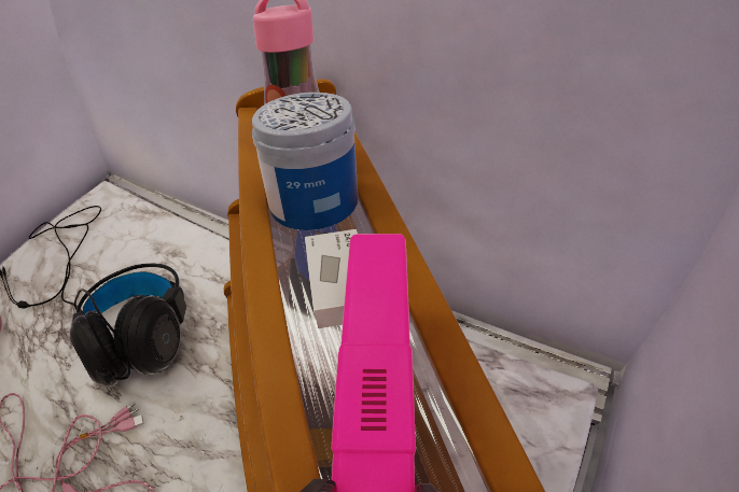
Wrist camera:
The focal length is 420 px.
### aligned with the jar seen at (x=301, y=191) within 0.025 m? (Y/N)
N.

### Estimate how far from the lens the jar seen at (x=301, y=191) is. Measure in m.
0.241

